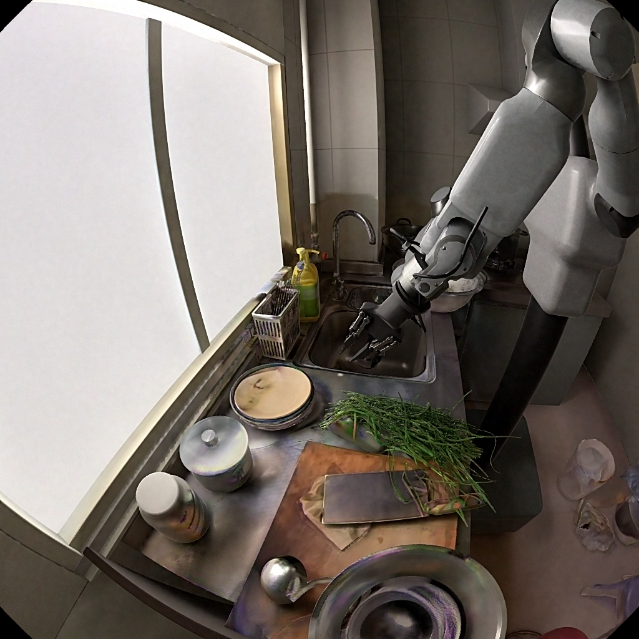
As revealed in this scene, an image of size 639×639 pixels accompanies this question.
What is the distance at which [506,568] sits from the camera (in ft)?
2.456

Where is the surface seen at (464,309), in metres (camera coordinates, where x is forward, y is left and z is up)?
(1.370, -0.731, 0.052)

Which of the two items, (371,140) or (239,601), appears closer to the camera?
(239,601)

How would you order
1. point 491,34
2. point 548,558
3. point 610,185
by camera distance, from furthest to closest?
1. point 491,34
2. point 548,558
3. point 610,185

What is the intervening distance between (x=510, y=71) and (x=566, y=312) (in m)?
1.453

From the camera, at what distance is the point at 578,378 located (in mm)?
1613

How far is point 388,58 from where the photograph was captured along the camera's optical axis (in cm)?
120.4

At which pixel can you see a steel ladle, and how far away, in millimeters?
[291,584], 299 millimeters

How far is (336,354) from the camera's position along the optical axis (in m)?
1.188

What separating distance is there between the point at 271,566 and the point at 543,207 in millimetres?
894

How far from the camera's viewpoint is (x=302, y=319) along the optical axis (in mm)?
1022

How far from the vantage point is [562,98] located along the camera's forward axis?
16.4cm

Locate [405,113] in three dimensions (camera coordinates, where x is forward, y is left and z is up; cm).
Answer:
(136.9, -49.5, 118.9)

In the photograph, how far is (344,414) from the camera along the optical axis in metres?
0.598

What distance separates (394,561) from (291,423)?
39.0cm

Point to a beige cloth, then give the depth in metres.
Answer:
(335, 535), 0.406 metres

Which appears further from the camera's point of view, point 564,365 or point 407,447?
point 564,365

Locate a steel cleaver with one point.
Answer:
(367, 502)

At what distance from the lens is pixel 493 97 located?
897 mm

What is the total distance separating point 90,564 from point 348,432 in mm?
580

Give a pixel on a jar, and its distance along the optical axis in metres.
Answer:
[176, 514], 0.360 metres
